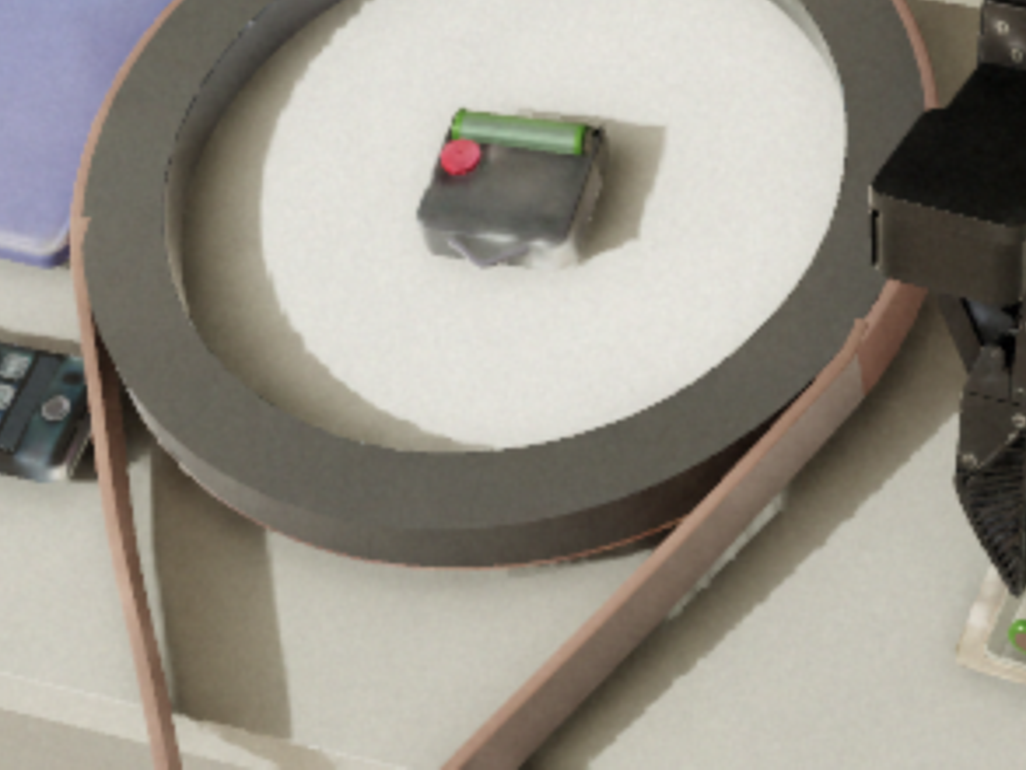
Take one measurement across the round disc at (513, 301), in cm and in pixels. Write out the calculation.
Actual size ~ 29.5 cm
Endpoints: (77, 301), (920, 301)
Apparent size = 920 - 77 = 843 px
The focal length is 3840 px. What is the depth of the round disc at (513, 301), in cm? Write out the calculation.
Depth = focal length * actual size / apparent size = 3840 * 29.5 / 843 = 134.4 cm
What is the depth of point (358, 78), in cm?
141.3
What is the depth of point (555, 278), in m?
1.349
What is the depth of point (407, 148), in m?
1.391
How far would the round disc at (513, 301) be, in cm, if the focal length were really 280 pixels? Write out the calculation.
Depth = focal length * actual size / apparent size = 280 * 29.5 / 843 = 9.8 cm
